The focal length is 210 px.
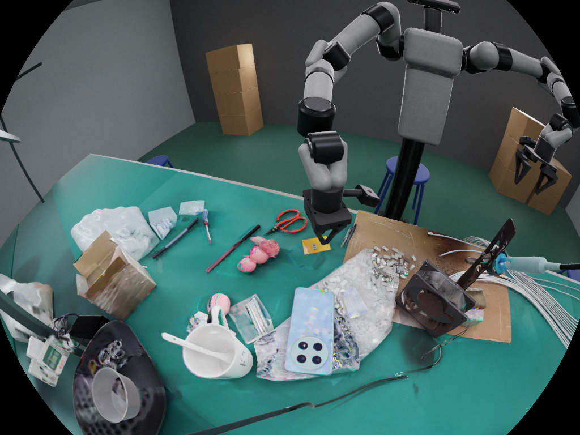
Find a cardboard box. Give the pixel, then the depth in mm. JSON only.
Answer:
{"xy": [121, 280], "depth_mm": 338}

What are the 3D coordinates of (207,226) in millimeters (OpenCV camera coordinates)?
(-224, 25, 545)

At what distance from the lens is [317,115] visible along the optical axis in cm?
30.5

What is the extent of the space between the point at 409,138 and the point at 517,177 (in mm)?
426

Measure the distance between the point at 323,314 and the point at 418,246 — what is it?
29.3 cm

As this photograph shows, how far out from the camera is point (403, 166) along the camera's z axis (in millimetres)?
864

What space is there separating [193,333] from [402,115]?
2.750 feet

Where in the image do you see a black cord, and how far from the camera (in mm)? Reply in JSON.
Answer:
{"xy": [214, 429], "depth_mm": 66}

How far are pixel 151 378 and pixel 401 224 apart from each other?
2.171 ft

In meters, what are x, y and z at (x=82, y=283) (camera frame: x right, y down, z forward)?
(-0.455, 0.145, 0.289)

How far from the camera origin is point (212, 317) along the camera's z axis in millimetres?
272

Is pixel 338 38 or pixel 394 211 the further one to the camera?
pixel 394 211

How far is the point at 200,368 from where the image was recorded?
229mm

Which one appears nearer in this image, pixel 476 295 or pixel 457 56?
pixel 476 295

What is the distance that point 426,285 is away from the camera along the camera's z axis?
264mm

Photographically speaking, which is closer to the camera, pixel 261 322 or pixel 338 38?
pixel 261 322

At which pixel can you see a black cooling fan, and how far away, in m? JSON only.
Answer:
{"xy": [426, 304], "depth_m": 0.289}

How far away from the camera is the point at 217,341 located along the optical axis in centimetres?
28.2

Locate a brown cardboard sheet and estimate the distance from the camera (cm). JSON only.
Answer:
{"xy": [363, 233], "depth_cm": 49.5}

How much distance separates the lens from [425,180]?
1141 mm

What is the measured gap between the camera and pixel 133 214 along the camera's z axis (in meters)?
0.555
